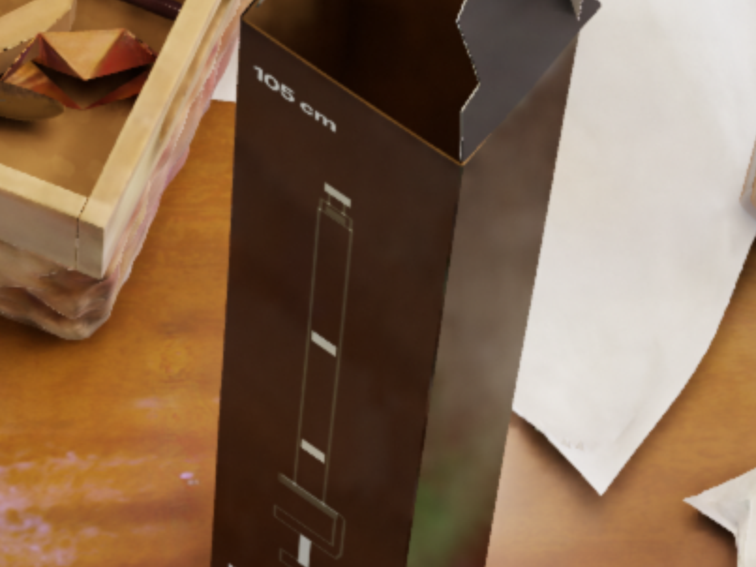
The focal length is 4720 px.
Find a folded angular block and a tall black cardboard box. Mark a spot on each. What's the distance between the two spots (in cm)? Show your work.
Folded angular block: pixel (105, 49), depth ≈ 193.0 cm
Tall black cardboard box: pixel (353, 395), depth ≈ 161.9 cm
Offset across the image ≈ 14.6 cm
Depth offset = 193.0 - 161.9 = 31.1 cm
Total distance = √(offset across the image² + depth offset²) = √(14.6² + 31.1²) = 34.4 cm
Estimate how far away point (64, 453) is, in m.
1.869
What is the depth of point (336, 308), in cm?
157.7
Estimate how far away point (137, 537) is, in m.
1.851
